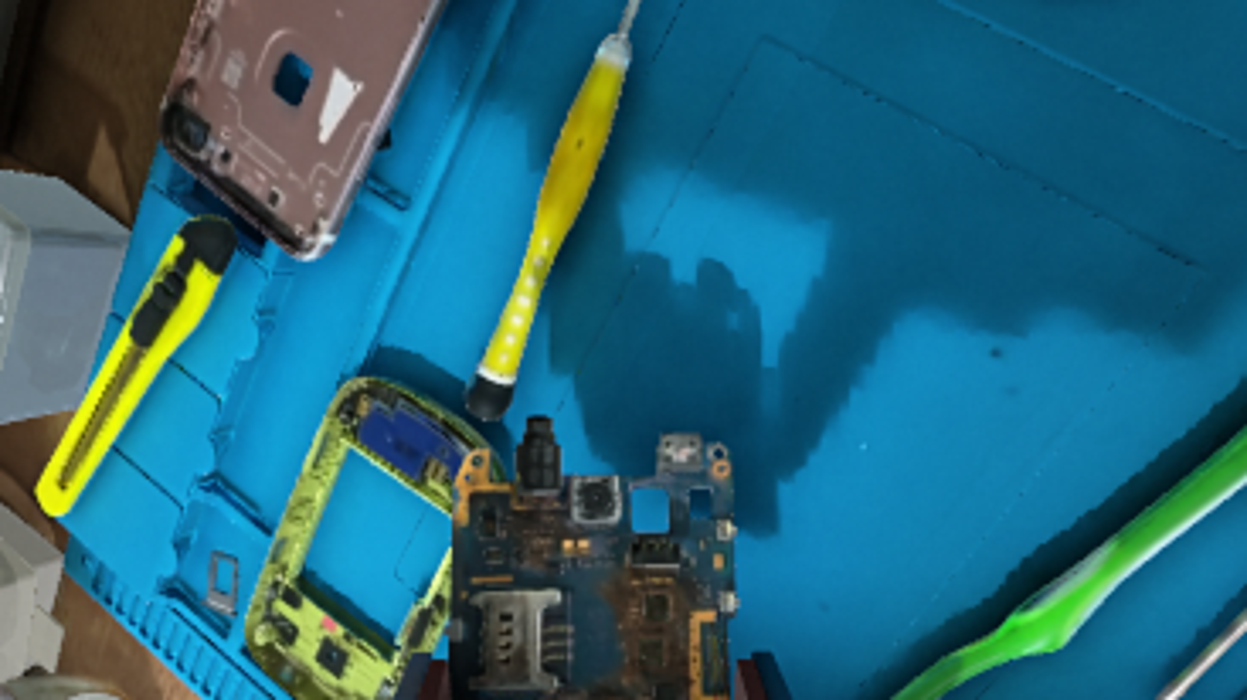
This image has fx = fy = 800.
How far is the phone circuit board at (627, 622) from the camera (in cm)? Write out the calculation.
Physical size ≈ 5.3 cm
Edges: (448, 620), (726, 624)
Size in pixels = sqrt((726 - 448)^2 + (624 - 620)^2) = 278 px
Distance = focal length * physical size / size in pixels = 800 * 5.3 / 278 = 15.3 cm
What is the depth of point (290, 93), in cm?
22.5
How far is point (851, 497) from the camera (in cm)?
18.5
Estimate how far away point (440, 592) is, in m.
0.23
